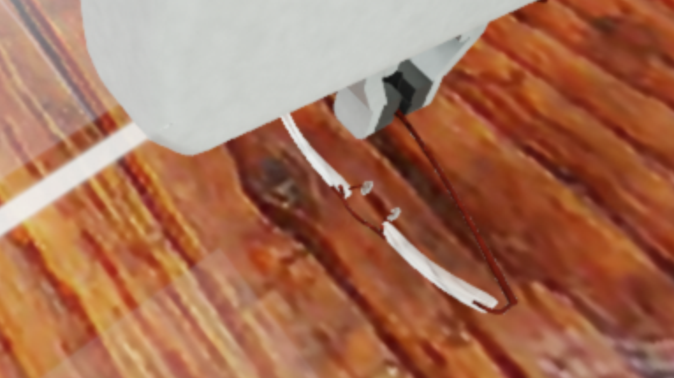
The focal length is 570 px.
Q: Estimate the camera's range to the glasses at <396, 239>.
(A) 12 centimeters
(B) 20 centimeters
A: B
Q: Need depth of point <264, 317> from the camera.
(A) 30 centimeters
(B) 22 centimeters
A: B
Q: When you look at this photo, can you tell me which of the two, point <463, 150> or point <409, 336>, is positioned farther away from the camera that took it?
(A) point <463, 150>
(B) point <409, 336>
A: A
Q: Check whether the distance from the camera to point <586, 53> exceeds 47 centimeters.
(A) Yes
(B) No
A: B
